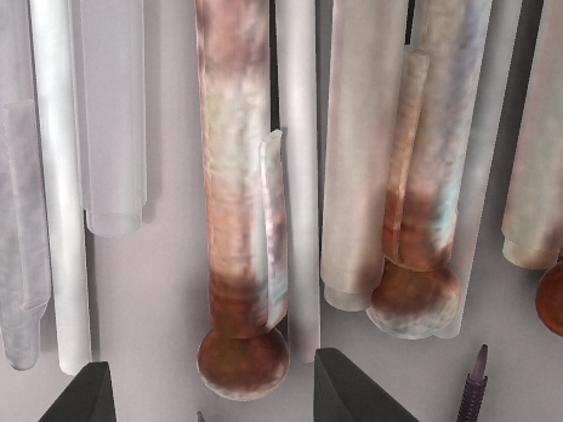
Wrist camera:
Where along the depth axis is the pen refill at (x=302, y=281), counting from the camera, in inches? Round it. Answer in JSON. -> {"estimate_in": 6}
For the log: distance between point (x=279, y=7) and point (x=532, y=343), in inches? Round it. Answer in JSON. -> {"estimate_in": 3}
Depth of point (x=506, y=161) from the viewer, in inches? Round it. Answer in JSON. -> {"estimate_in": 6}
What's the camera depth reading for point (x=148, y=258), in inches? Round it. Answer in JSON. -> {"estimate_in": 6}
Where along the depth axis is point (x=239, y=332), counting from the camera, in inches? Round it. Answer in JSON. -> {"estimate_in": 6}
